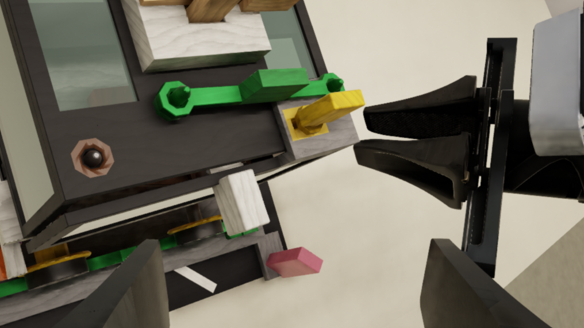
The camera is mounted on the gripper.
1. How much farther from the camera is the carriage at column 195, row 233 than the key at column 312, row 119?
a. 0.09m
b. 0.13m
b
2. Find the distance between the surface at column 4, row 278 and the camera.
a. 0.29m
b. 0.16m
a
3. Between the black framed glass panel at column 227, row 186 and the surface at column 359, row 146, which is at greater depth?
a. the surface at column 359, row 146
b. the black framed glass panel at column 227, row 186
a
